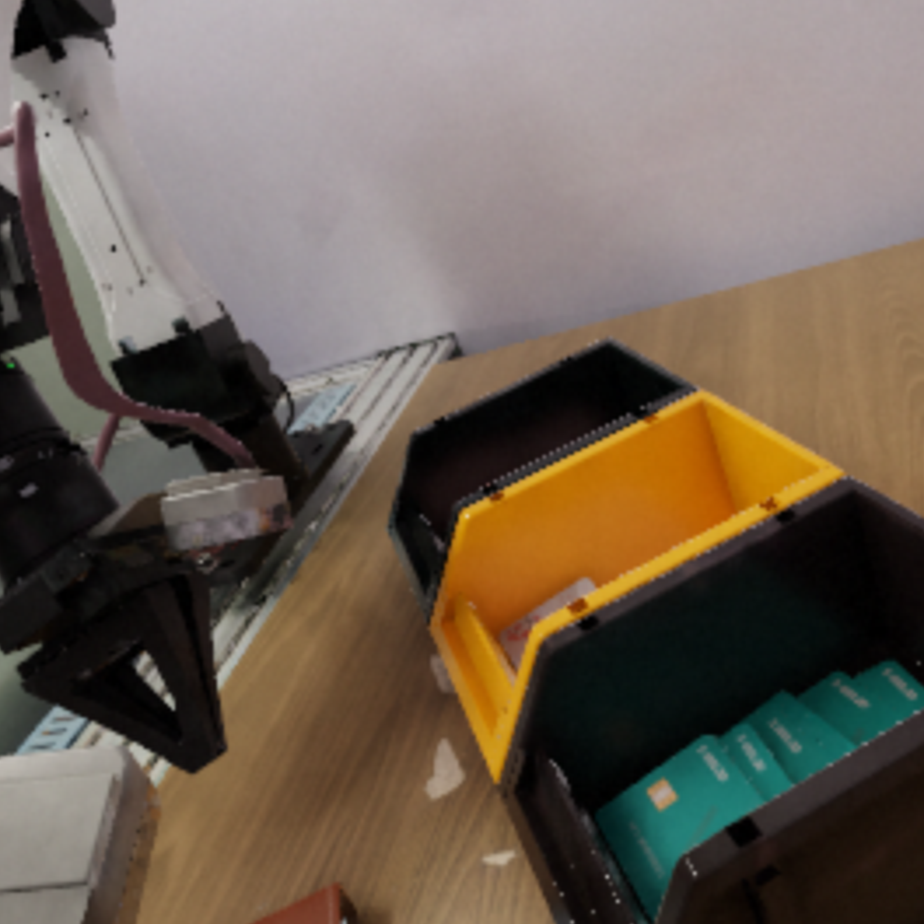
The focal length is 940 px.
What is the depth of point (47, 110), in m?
0.587
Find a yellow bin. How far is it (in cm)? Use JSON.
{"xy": [652, 498], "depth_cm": 48.6}
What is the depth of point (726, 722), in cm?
37.8
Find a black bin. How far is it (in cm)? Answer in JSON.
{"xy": [481, 460], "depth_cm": 58.6}
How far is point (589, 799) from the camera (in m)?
0.368
